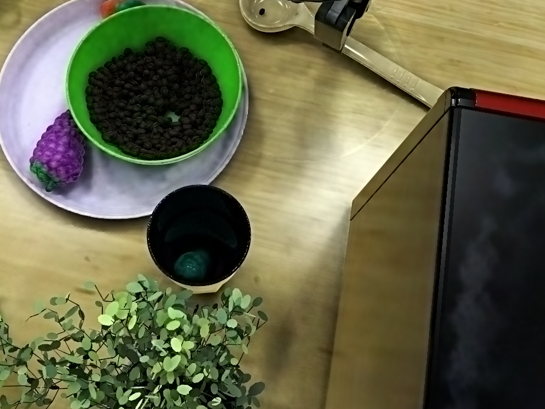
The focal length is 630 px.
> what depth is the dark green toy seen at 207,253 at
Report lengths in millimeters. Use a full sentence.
Seen from the camera, the dark green toy seen at 207,253 lies at a depth of 533 millimetres.
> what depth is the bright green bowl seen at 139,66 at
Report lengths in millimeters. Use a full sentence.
Seen from the camera, the bright green bowl seen at 139,66 lies at a depth of 614 millimetres.
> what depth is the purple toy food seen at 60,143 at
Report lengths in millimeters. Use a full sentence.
Seen from the camera, the purple toy food seen at 60,143 lies at a depth of 566 millimetres.
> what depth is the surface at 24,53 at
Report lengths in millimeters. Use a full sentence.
Seen from the camera, the surface at 24,53 lies at a depth of 621 millimetres.
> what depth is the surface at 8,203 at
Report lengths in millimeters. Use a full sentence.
Seen from the camera, the surface at 8,203 lies at a depth of 589 millimetres.
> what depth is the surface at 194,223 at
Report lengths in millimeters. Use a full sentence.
Seen from the camera, the surface at 194,223 lies at a depth of 545 millimetres.
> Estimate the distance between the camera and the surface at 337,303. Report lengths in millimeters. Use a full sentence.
The surface at 337,303 appears at a camera distance of 591 millimetres.
